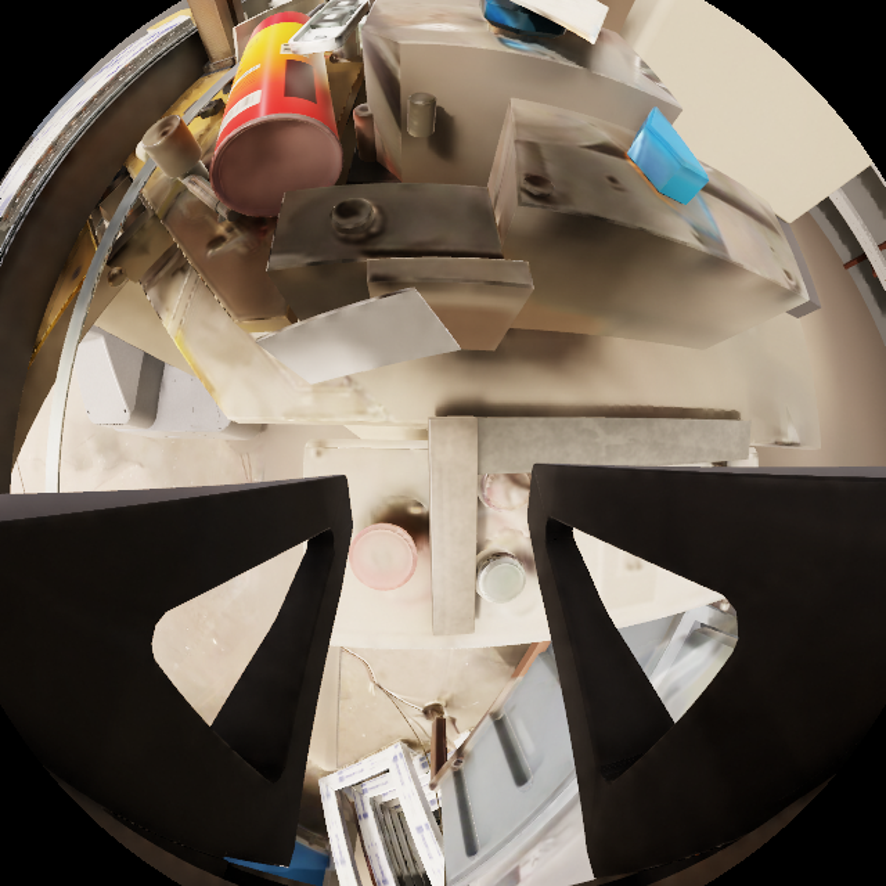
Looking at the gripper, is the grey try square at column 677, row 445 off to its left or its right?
Right
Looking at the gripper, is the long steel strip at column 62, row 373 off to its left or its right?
Left
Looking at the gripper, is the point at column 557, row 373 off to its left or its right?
Right
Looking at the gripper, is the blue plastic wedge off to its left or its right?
Right
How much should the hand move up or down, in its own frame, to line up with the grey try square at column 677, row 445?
25 mm down
